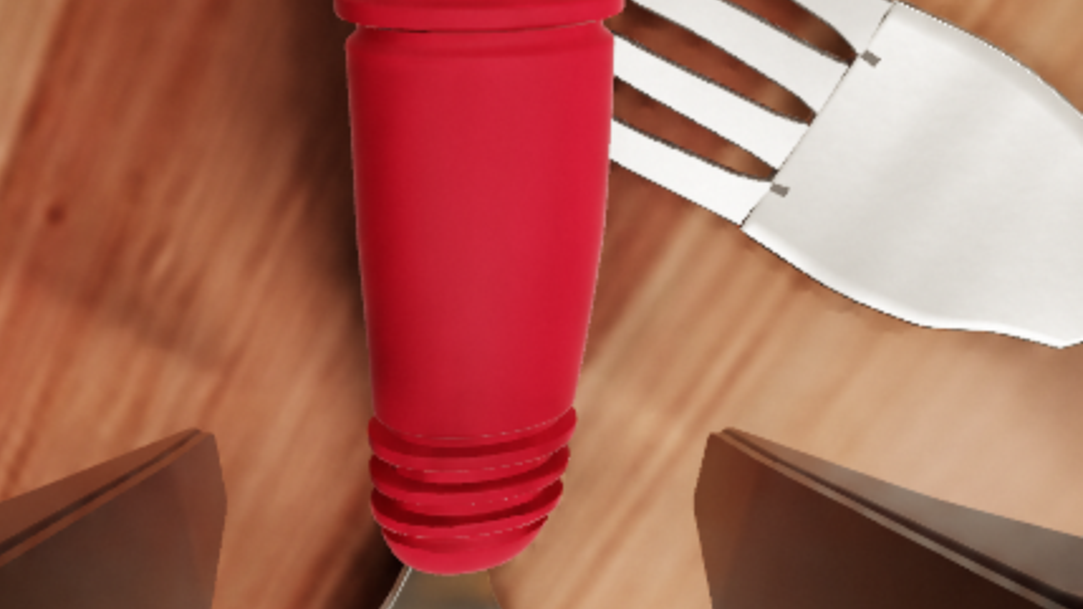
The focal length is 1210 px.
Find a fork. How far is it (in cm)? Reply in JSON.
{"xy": [930, 147], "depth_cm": 11.2}
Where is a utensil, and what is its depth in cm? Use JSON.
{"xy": [478, 26], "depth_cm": 9.4}
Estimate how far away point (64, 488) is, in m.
0.08
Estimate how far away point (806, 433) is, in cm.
12.9
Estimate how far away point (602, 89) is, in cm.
10.2
